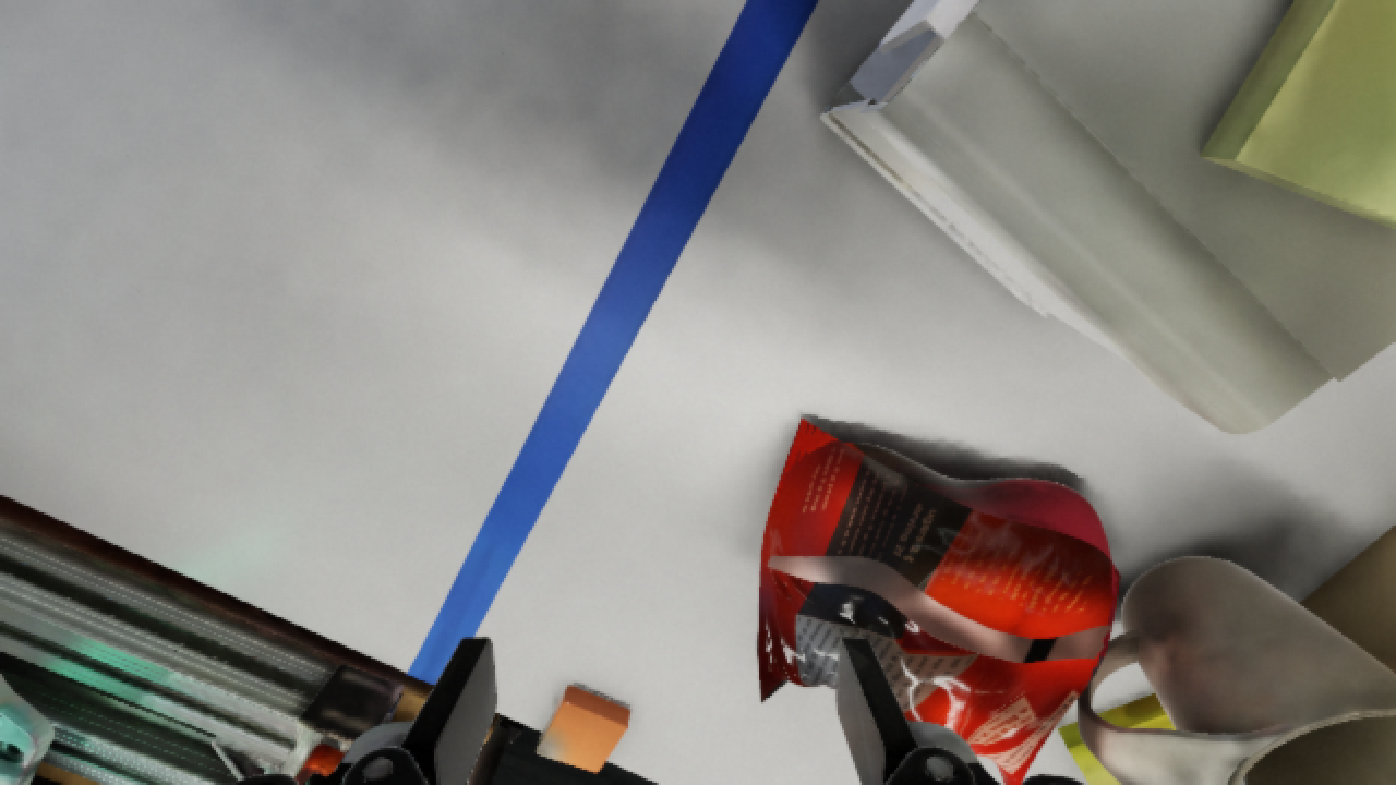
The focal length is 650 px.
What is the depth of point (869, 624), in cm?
26.7
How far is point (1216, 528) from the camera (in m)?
0.311
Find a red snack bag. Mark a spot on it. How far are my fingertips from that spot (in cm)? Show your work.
Where the fingertips would meet: at (671, 637), depth ≈ 17.8 cm
Red snack bag: at (873, 535), depth ≈ 27.7 cm
Ahead = object depth − fingertip depth = 27.7 − 17.8 = 9.9 cm
Right of the fingertips ≈ 8.2 cm
Down from the fingertips ≈ -0.6 cm
Total distance = √(ahead² + right² + down²) = √(9.9² + 8.2² + (-0.6)²) = 12.9 cm
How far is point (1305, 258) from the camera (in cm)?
13.2
